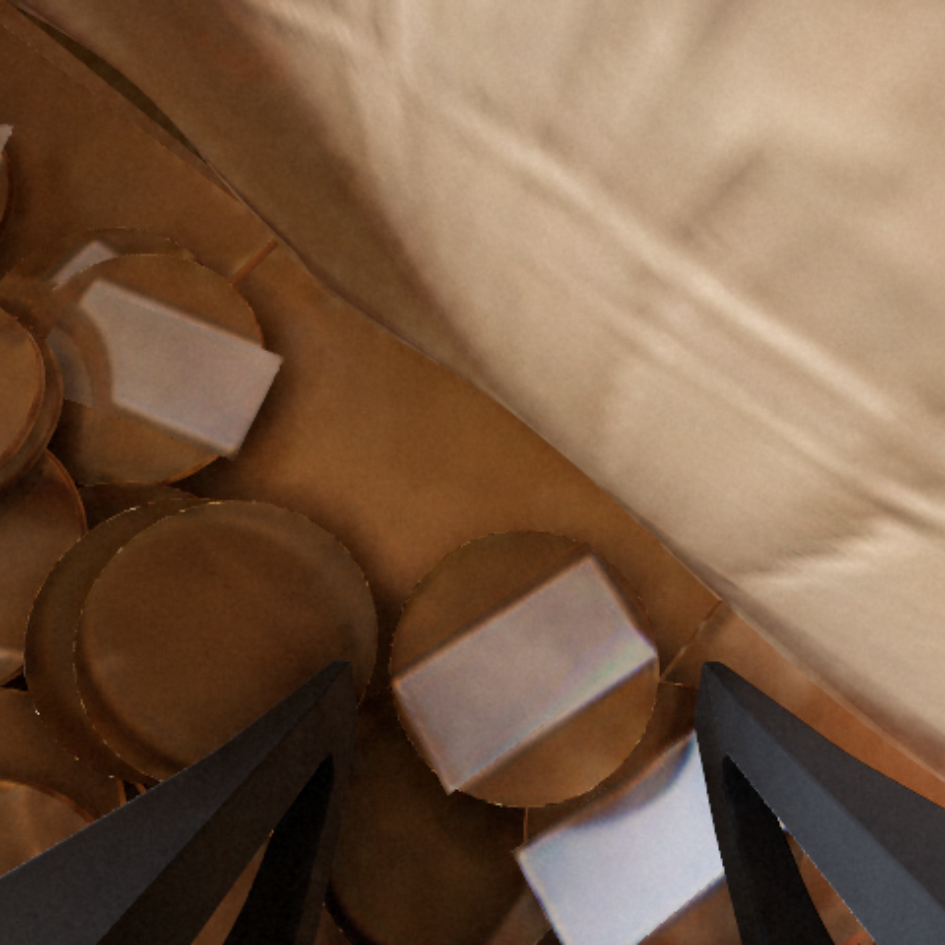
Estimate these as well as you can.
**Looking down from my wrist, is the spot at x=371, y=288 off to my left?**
Yes.

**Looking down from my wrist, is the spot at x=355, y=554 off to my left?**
Yes.

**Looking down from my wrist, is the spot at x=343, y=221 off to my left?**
Yes.

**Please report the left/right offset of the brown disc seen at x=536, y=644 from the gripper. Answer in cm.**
It comes to 0.2 cm to the right.

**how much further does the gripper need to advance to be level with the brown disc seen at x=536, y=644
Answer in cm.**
Approx. 1.1 cm.

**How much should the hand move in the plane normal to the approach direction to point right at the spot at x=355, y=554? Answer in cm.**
It's 3.4 cm to the left and 1.0 cm up in the gripper's frame.

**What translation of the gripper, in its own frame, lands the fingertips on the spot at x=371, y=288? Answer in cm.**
The TCP reaches the spot at x=371, y=288 after a tool-frame translation of 2.7 cm to the left, 6.2 cm up and 3.0 cm forward.

